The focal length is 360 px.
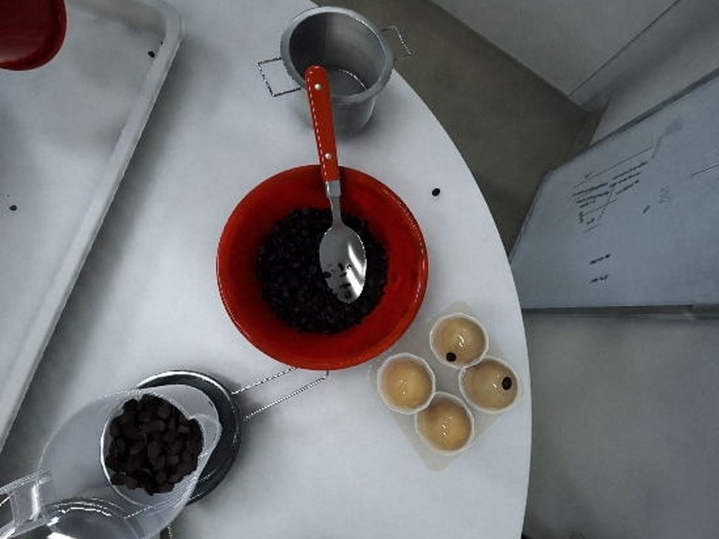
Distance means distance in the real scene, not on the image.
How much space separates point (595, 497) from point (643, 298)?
323 millimetres

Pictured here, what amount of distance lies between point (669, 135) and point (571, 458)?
69.6 cm

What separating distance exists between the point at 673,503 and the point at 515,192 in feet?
3.210

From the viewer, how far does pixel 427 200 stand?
0.362 meters

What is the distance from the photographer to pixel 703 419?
1.441 feet

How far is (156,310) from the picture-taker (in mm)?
310

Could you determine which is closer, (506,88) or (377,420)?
(377,420)

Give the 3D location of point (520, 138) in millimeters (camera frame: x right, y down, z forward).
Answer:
(587, -480, 1255)

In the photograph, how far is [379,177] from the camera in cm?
35.9

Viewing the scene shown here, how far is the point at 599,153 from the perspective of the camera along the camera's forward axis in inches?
38.17

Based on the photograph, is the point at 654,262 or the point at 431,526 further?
the point at 654,262

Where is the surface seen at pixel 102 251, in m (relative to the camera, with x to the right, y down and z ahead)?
(-0.215, -0.016, 0.312)

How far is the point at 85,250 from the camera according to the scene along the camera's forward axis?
284mm

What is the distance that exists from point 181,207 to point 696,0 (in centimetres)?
135.9

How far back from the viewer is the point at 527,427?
1.104 ft

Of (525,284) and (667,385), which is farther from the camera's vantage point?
(525,284)

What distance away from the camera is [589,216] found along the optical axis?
2.813ft
